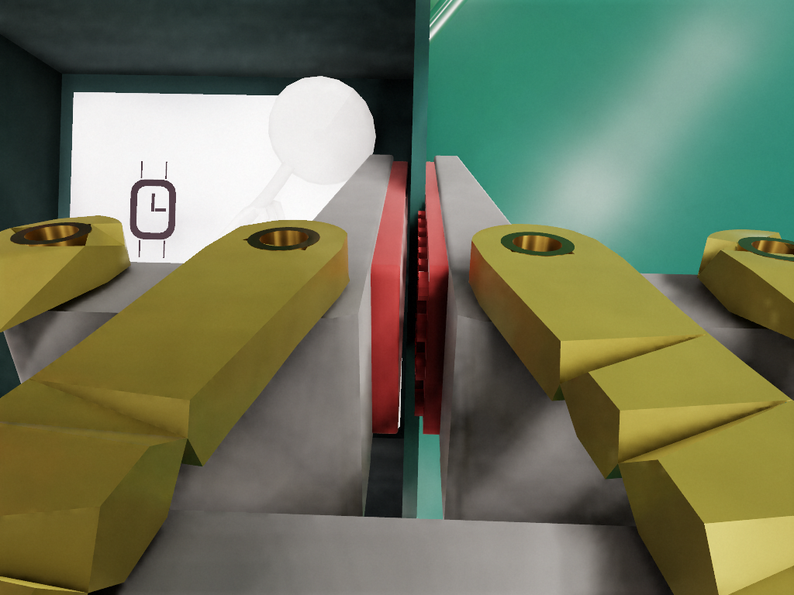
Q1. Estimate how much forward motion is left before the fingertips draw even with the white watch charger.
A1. About 1.4 inches

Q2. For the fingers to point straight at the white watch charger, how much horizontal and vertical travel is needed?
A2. Left 0.9 inches, up 0.6 inches

